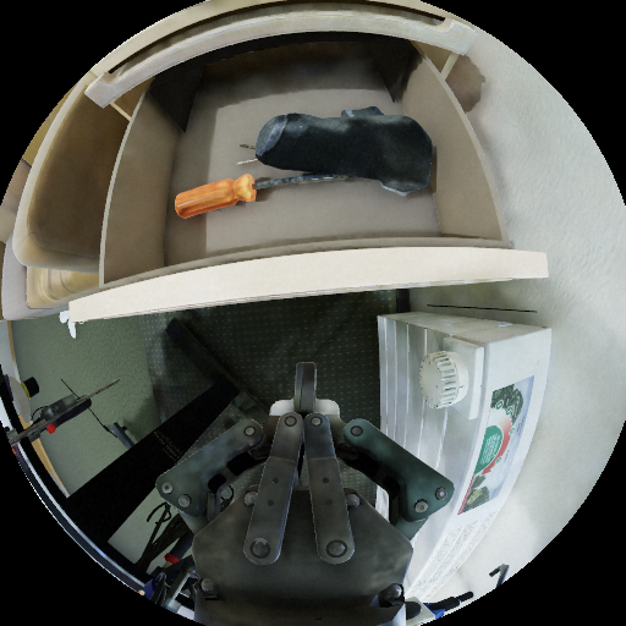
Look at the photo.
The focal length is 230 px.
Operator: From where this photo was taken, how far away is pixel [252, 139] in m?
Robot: 0.212 metres.
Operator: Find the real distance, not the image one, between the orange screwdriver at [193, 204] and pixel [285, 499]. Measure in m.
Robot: 0.246 metres.
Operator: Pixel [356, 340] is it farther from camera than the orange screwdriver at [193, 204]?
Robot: Yes.
